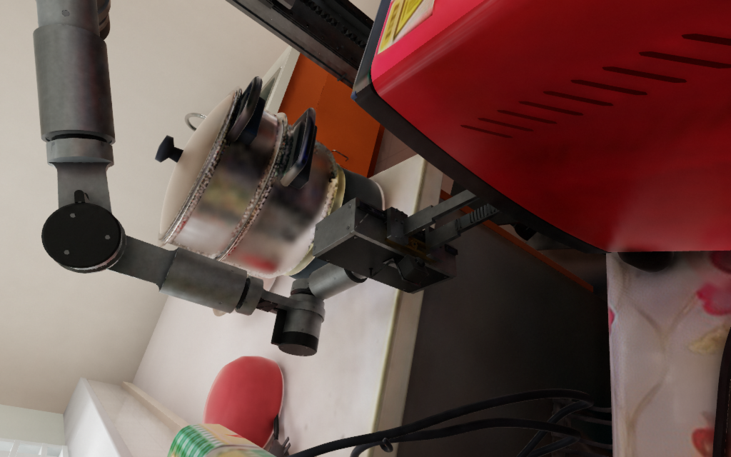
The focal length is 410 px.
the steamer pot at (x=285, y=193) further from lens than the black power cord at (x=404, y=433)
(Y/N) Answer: Y.
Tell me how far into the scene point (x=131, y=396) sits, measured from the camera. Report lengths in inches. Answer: 64.2 inches.
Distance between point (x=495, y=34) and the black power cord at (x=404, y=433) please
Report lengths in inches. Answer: 13.9 inches.
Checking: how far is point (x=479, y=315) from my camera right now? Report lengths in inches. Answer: 30.7 inches.
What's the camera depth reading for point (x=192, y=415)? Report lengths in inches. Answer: 44.4 inches.
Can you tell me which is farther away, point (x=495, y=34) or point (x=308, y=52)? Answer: Point (x=308, y=52).
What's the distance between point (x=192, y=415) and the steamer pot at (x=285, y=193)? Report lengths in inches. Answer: 32.7 inches.
